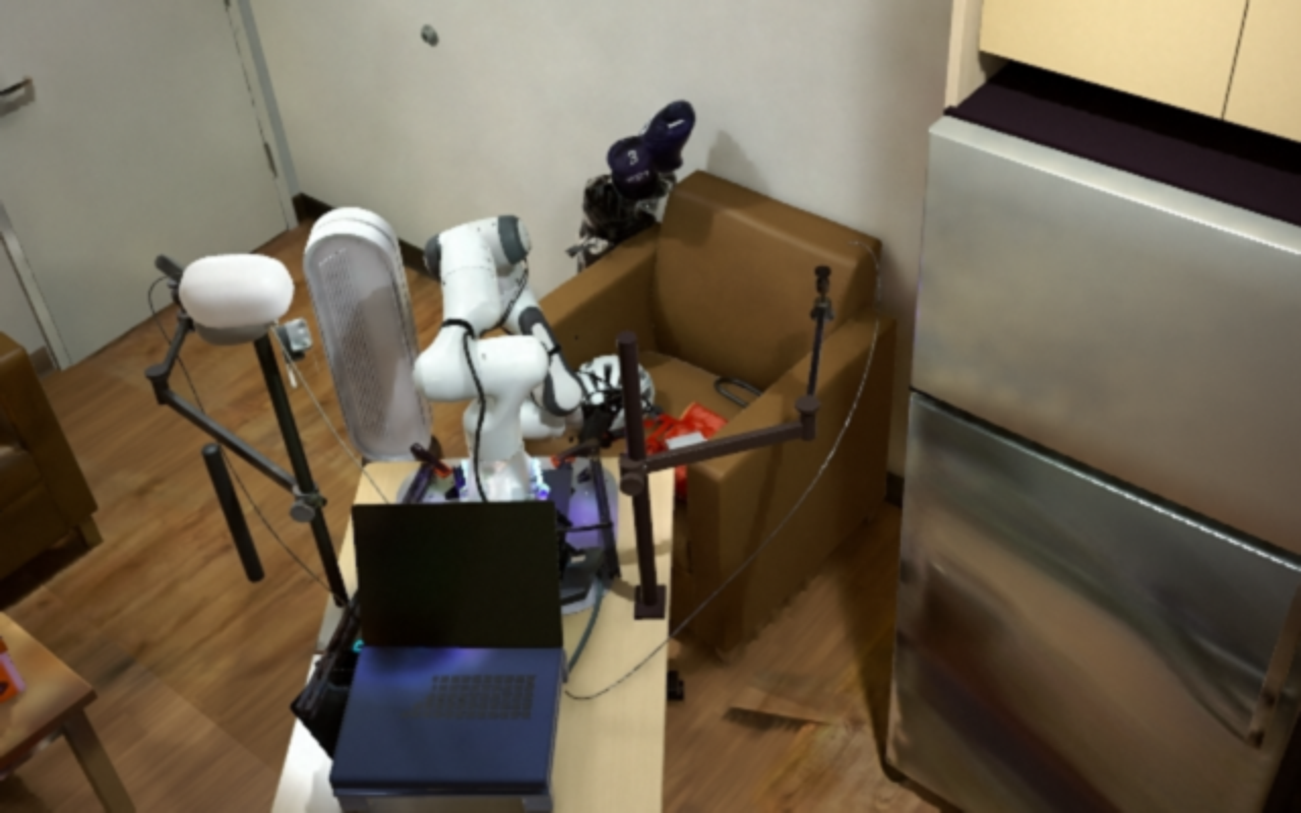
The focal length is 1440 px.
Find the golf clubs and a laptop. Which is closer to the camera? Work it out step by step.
Golf clubs: at (643, 155), depth ≈ 344.6 cm
Laptop: at (458, 602), depth ≈ 256.1 cm
Comparison: 256.1 < 344.6
Closer to the camera: laptop
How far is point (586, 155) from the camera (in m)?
3.990
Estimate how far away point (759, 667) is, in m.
3.549
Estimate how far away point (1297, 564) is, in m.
2.182
